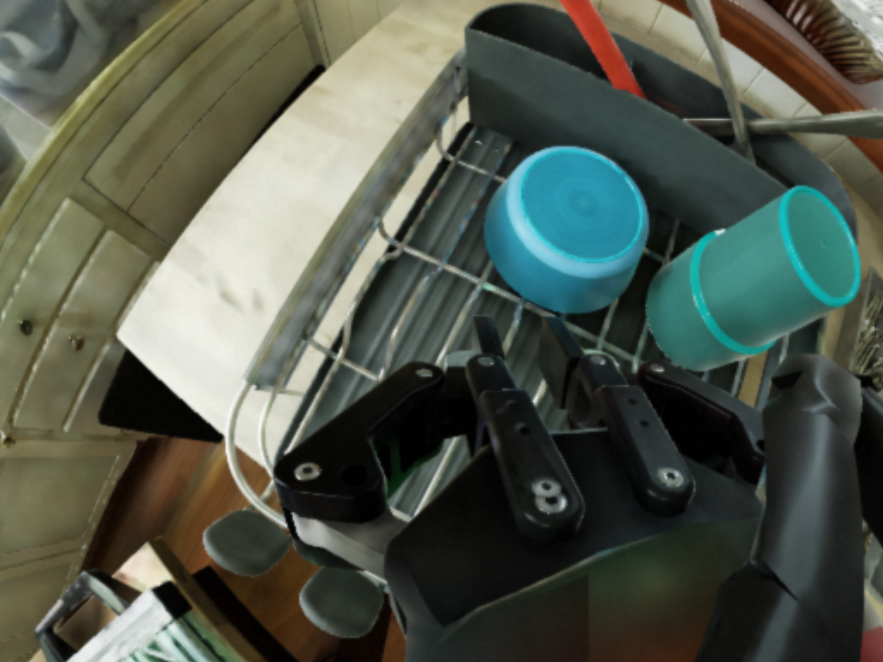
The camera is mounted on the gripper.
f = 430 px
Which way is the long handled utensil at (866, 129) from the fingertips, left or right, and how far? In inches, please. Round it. Approximately 9 inches to the right.
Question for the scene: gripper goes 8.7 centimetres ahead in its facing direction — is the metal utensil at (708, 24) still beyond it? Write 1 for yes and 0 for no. 0
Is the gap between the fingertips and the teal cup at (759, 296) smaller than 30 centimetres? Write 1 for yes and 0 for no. 1
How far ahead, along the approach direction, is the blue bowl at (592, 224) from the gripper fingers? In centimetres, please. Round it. 10 centimetres forward.
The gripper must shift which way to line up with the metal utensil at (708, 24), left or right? The answer is right.
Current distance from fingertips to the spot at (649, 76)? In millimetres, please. I estimate 223 millimetres.
